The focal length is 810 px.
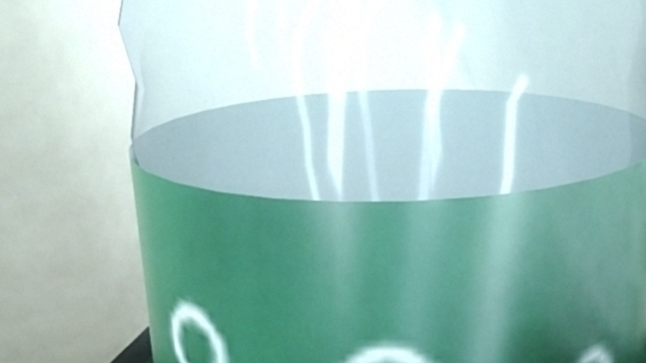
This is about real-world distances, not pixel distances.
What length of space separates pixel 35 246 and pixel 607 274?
0.27 metres

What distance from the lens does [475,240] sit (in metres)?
0.07

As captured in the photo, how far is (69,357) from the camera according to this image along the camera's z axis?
1.006 ft

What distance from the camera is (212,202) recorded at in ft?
0.25

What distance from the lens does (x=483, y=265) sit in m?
0.07

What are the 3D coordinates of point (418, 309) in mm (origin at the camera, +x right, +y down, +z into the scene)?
(9, 12, 72)

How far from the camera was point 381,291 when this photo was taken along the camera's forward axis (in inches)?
2.84

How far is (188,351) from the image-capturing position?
8.5cm

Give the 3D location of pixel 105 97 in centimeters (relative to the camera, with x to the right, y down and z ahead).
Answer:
(-8.2, -3.2, 31.6)

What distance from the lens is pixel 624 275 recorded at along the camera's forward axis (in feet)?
0.26

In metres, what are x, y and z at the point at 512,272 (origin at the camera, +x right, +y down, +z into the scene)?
(0.017, 0.008, 0.073)

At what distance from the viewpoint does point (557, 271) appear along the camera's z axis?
0.07 m

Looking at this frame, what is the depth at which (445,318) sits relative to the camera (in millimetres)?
73
